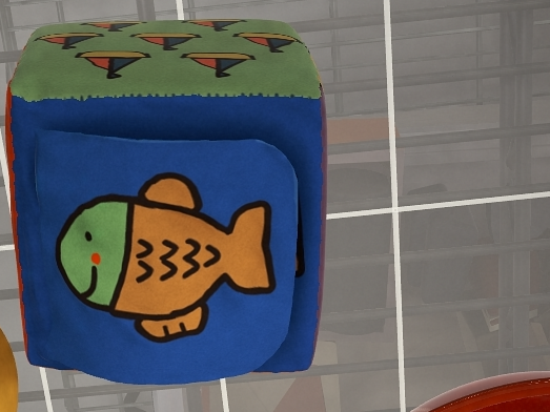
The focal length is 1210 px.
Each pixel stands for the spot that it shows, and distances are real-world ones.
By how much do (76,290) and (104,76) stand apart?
2.08 inches

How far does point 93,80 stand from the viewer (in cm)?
29.1

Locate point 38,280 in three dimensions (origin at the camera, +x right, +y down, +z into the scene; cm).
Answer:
(-5.9, 1.8, 29.9)

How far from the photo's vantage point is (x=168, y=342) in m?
0.295

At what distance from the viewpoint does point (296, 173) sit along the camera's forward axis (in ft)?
0.964

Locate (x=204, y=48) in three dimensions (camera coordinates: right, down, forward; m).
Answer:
(-0.018, -0.041, 0.313)

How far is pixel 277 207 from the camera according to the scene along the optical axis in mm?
289

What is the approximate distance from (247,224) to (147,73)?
0.145 ft

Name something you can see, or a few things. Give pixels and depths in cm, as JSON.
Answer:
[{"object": "colourful toy cube", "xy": [117, 167], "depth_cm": 28.3}]

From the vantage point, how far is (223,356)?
0.302 meters

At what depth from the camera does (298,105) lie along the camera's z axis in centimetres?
28.8

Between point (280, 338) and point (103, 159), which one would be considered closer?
point (103, 159)

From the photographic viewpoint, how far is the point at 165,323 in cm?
29.4

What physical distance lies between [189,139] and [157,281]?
0.035 m

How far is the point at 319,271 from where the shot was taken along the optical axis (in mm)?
306

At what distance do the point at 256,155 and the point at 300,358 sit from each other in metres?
0.061
